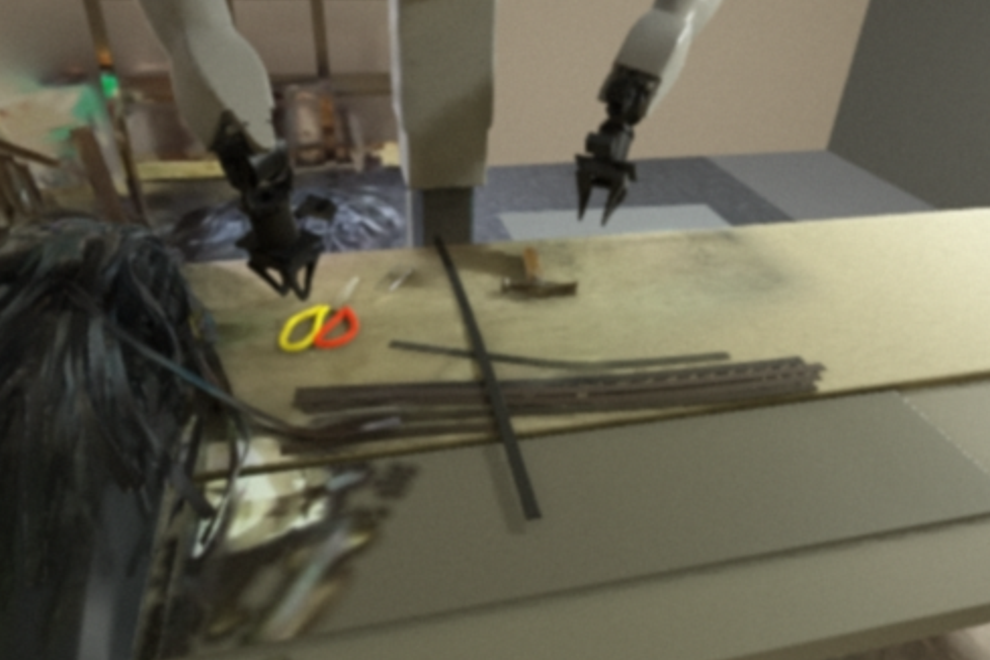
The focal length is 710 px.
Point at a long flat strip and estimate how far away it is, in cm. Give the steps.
Location: (569, 407)
Endpoints: (508, 414), (817, 388)
Size in pixels = sqrt((817 - 508)**2 + (414 - 388)**2) = 310 px
Physical size ~ 42.1 cm
Depth = focal length * physical size / size in pixels = 710 * 42.1 / 310 = 96.4 cm
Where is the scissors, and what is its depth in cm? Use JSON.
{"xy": [335, 304], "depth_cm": 109.6}
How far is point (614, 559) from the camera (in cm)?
72.5
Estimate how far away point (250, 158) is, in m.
0.853
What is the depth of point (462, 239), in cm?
155.9
